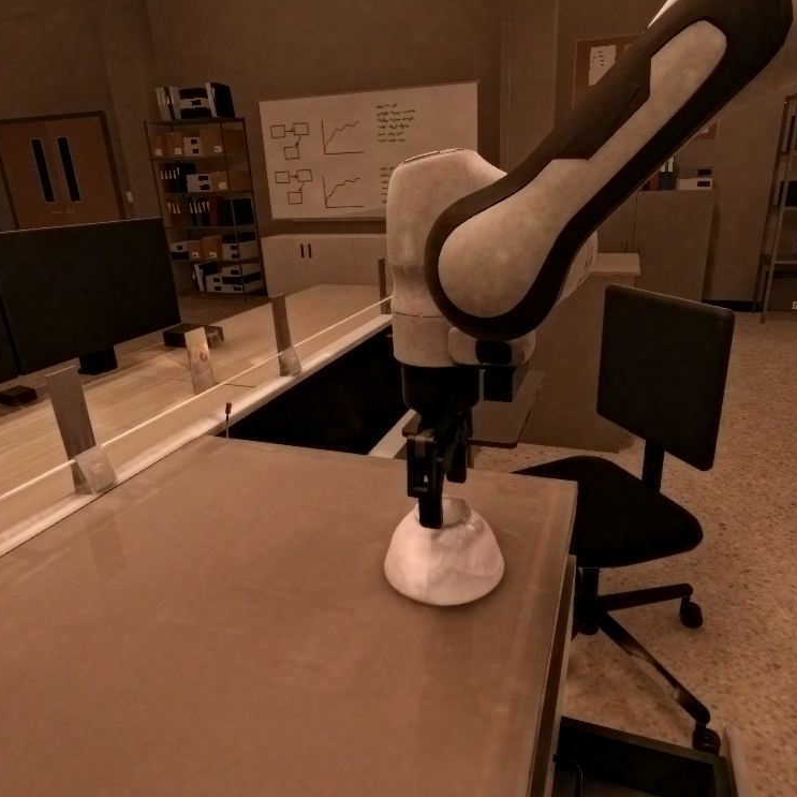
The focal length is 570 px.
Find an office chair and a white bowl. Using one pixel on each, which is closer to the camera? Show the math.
Office chair: at (645, 396), depth ≈ 144.8 cm
White bowl: at (460, 572), depth ≈ 56.7 cm
Compare the depths: 56.7 < 144.8
Closer: white bowl
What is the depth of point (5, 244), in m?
1.365
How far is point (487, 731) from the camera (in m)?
0.439
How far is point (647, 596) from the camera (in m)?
1.593
